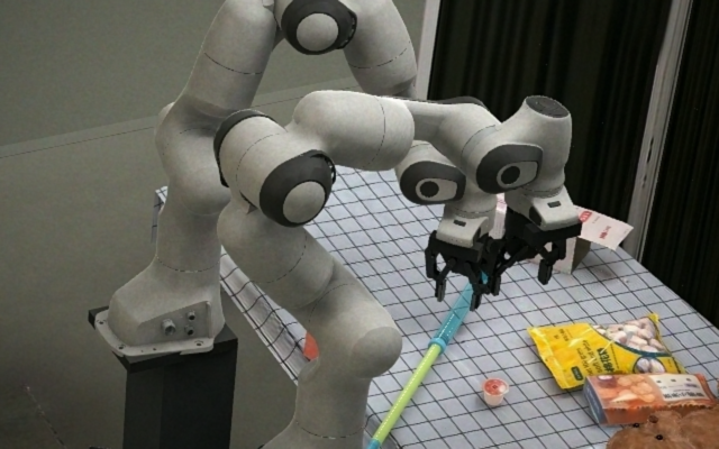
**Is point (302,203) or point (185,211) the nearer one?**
point (302,203)

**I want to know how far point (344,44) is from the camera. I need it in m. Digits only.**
4.17

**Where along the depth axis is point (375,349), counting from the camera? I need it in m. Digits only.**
3.85

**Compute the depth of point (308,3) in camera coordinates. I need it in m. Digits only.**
4.10

